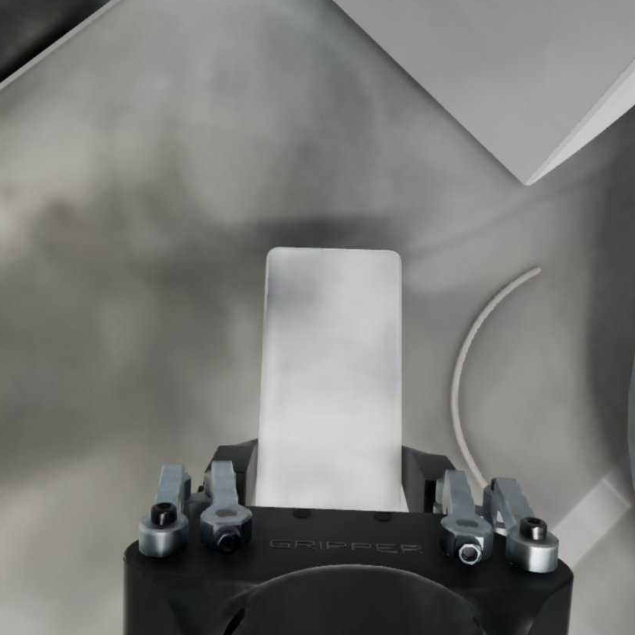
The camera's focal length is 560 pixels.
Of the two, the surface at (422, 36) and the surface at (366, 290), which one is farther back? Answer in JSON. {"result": "surface at (422, 36)"}
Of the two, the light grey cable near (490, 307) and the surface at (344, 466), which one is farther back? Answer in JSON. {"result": "light grey cable near (490, 307)"}
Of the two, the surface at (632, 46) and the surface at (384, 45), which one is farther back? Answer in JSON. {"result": "surface at (384, 45)"}
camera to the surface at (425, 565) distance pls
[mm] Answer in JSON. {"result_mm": 113}
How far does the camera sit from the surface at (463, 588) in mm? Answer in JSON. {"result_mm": 105}
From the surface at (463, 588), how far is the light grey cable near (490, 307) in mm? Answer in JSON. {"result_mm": 319}
